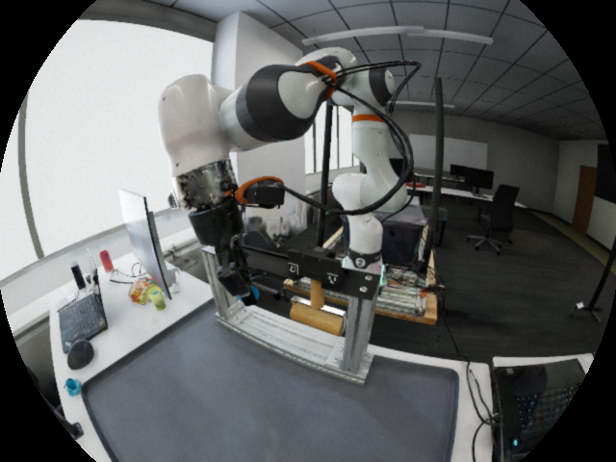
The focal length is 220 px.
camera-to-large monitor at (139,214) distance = 20.4 inches
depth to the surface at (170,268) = 37.1 inches
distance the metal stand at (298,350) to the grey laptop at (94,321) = 30.8 inches
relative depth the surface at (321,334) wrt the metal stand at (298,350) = 4.1 inches
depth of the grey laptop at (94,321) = 18.7 inches
